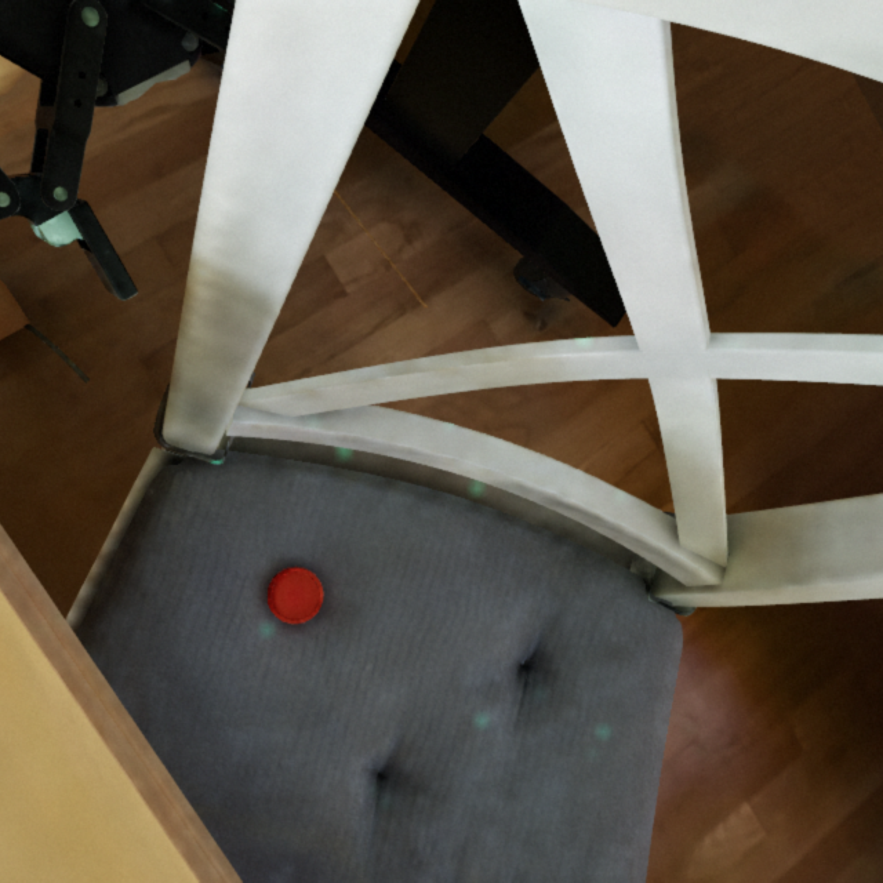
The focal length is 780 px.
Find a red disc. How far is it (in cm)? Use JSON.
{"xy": [284, 591], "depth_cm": 46.3}
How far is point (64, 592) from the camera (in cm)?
88.0
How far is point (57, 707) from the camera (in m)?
0.182
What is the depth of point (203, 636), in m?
0.451
